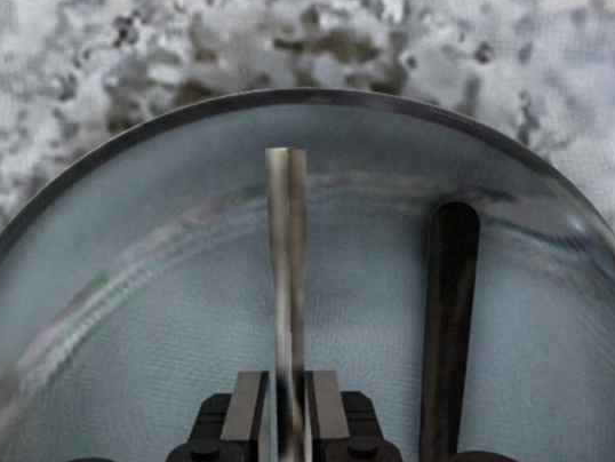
Operator: What depth does the camera see the silver metal utensil at 284,194 at (centimetres)?
Robot: 14.2 cm.
Operator: Check whether the distance from the camera to the spot at 105,331 is below 49 cm. Answer yes or no.
Robot: Yes.
Operator: The spot at 388,168 and the spot at 237,406: which of them is farther from the lens?
Robot: The spot at 388,168.
Operator: Compared with the spot at 237,400, is the spot at 190,210 closer to the camera? Answer yes or no.
Robot: No.
